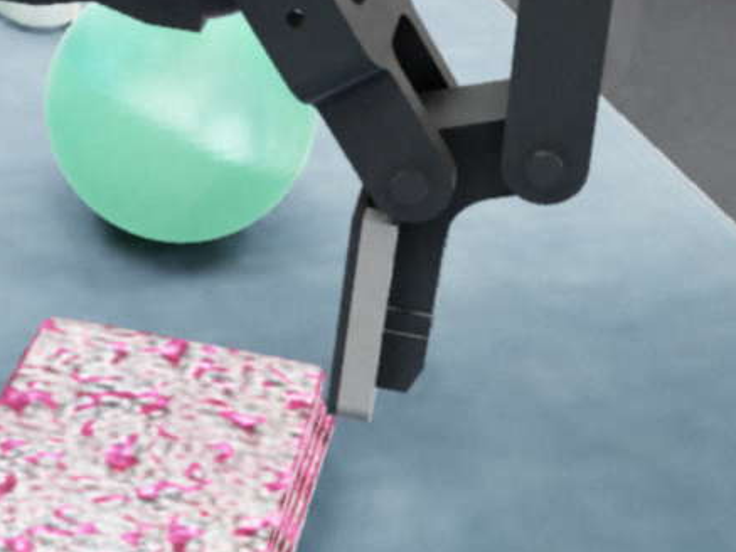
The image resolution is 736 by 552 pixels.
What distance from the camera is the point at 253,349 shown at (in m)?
0.384

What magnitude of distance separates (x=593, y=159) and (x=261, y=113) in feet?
0.419

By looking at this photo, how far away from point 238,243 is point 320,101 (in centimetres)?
18.2

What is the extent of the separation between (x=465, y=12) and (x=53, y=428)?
271 millimetres

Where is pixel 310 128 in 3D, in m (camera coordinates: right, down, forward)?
(-0.013, -0.034, 0.402)

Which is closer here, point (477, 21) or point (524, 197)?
point (524, 197)

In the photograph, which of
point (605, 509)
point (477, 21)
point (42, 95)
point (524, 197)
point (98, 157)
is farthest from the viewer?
point (477, 21)

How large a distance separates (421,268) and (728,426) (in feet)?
0.470

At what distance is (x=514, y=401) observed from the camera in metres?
0.379

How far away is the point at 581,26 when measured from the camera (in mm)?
231

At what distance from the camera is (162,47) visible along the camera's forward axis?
14.91 inches

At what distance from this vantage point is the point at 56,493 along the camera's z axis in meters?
0.310

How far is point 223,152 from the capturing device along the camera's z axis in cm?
38.2

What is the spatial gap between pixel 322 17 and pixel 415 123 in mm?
21

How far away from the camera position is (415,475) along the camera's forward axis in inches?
13.88

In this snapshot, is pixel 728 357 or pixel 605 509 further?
pixel 728 357

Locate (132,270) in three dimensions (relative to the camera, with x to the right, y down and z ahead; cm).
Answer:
(-5.5, -0.1, 40.5)

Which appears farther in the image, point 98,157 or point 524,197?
point 98,157

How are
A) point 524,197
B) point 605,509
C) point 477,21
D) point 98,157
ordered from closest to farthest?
1. point 524,197
2. point 605,509
3. point 98,157
4. point 477,21

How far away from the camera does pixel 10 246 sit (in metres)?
0.408

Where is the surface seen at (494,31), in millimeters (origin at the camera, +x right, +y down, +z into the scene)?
(39, -76, 547)

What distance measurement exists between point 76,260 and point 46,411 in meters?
0.081

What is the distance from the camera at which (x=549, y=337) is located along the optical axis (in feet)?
1.318
